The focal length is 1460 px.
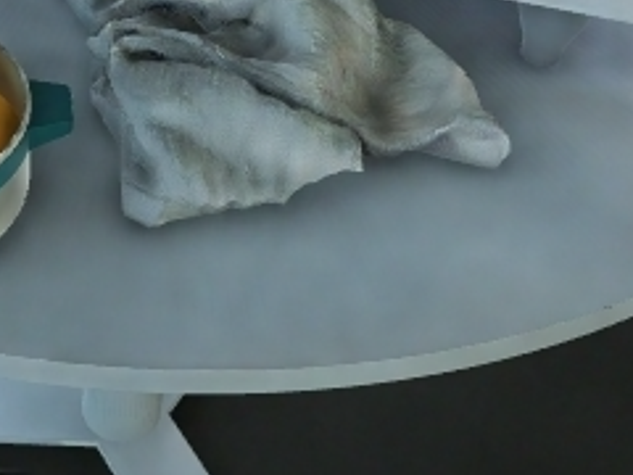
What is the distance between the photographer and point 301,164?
71.0 centimetres

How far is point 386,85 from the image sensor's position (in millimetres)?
768

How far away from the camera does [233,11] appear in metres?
0.746

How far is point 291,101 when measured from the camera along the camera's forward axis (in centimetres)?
71.2

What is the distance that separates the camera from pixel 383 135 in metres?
0.751

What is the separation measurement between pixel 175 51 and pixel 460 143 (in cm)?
15.4

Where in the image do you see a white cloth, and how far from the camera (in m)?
[254, 85], 0.709 m

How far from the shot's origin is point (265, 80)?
71.0cm

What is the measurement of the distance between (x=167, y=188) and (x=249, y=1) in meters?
0.115

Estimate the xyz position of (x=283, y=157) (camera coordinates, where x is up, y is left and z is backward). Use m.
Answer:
(0.039, 0.016, -0.708)

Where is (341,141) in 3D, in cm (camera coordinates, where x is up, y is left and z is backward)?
(4.7, -1.2, -70.9)

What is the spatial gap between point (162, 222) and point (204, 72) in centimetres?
7.6

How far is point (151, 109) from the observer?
2.289 ft

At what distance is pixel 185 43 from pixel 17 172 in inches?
4.60

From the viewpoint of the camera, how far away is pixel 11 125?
2.161 feet
